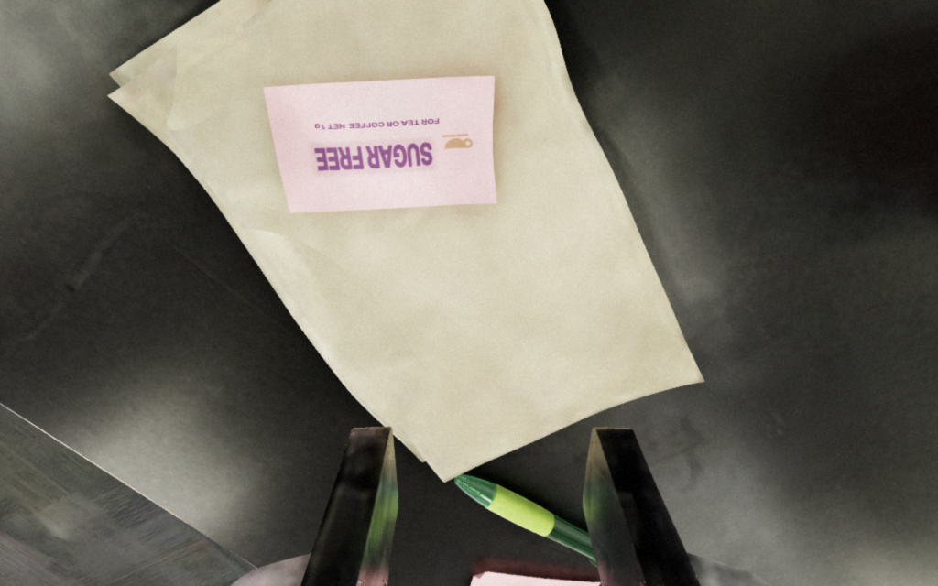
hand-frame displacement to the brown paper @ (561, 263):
Right by 2.5 centimetres; up by 1.2 centimetres; forward by 7.2 centimetres
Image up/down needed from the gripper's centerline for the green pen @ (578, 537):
Down
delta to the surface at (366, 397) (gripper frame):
Left by 4.0 centimetres; down by 3.6 centimetres; forward by 6.5 centimetres
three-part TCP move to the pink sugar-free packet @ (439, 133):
Left by 1.2 centimetres; up by 5.3 centimetres; forward by 6.9 centimetres
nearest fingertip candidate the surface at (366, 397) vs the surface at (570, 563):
The surface at (366, 397)
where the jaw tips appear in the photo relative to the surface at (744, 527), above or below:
Above
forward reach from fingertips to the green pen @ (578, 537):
7.2 centimetres
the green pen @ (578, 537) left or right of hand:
Right
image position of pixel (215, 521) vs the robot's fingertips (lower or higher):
Lower
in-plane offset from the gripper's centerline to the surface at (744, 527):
Right by 12.2 centimetres; down by 12.3 centimetres
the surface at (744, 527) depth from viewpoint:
22.4 centimetres
